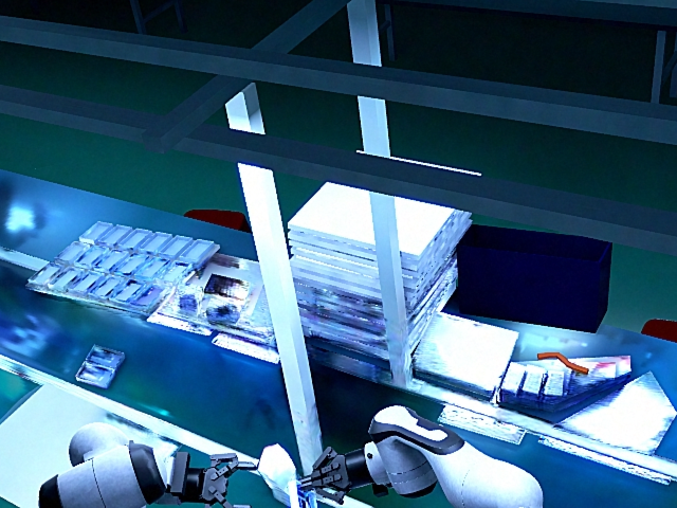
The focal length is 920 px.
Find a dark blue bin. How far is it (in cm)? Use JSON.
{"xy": [517, 264], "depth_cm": 258.3}
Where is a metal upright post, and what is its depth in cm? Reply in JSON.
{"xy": [263, 187], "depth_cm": 173.9}
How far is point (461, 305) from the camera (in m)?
2.76
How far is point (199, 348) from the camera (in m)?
2.85
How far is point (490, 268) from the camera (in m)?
2.63
